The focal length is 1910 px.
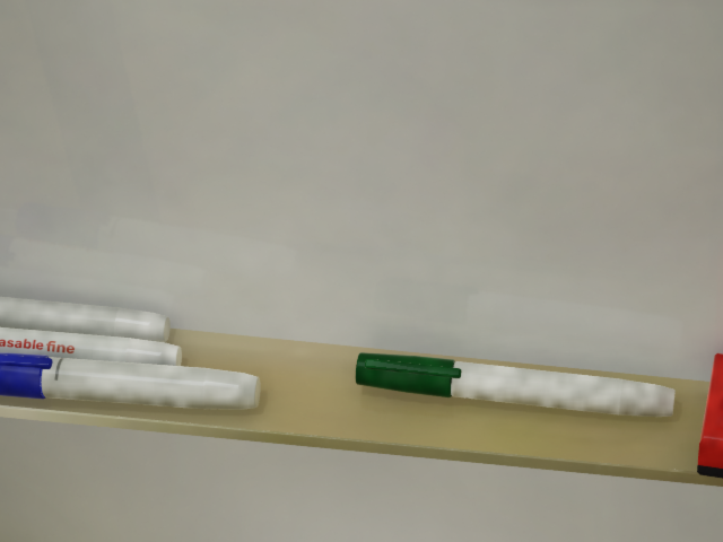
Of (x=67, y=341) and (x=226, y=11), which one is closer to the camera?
(x=226, y=11)

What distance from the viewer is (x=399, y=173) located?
2.587 feet

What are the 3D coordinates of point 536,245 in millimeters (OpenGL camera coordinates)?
(74, 11, -804)

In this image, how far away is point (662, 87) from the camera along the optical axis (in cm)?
72.7

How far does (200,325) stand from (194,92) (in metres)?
0.148

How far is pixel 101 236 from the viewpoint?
85.5cm

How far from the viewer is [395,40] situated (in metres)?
0.736

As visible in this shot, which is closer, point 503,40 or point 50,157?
point 503,40

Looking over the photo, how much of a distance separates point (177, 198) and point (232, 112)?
62 mm

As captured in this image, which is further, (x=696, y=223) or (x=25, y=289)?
(x=25, y=289)

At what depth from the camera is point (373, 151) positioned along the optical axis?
78.2cm

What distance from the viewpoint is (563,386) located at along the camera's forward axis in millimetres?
830

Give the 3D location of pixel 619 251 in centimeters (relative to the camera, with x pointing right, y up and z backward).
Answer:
(10.8, 0.8, -79.6)

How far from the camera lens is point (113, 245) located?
85.8 cm

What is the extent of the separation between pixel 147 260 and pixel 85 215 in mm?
36

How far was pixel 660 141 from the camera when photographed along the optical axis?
0.747m

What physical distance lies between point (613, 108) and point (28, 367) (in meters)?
0.293
